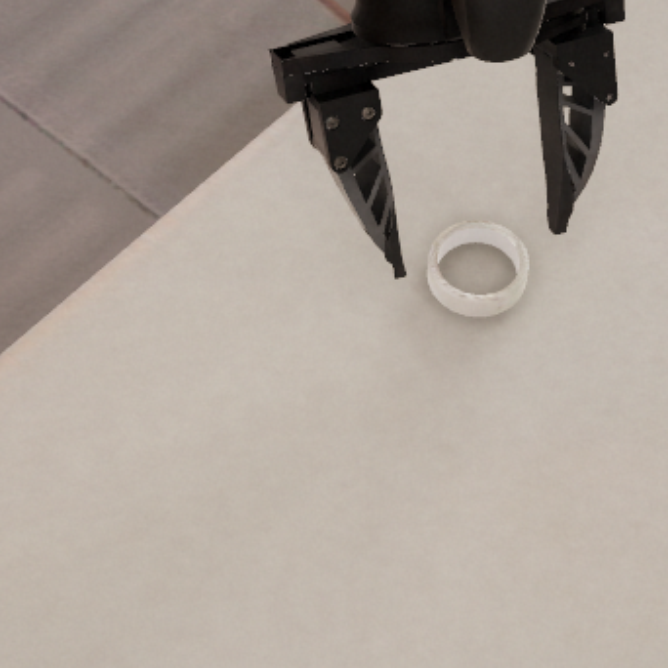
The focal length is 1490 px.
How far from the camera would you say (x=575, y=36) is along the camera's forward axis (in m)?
0.606

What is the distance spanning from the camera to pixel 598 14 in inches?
24.28

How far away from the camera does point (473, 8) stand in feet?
1.725

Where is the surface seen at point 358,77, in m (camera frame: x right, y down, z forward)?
(0.010, -0.103, 0.596)

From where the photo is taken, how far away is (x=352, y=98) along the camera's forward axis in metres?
0.588

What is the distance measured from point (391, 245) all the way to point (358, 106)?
2.68 inches

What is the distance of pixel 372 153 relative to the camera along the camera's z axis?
0.607 m

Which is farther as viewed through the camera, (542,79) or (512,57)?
(542,79)

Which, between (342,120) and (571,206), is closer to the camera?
(342,120)

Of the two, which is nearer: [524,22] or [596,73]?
[524,22]

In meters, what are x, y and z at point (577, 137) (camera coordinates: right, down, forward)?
(0.103, -0.084, 0.628)

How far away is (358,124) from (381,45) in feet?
0.107

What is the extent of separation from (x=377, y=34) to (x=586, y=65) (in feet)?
0.299

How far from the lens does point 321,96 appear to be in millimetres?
592

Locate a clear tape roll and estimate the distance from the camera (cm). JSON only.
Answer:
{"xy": [450, 237], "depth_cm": 67.6}

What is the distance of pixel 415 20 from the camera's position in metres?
0.571

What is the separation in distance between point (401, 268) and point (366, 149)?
5.8 cm

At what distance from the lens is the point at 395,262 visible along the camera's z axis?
2.090ft
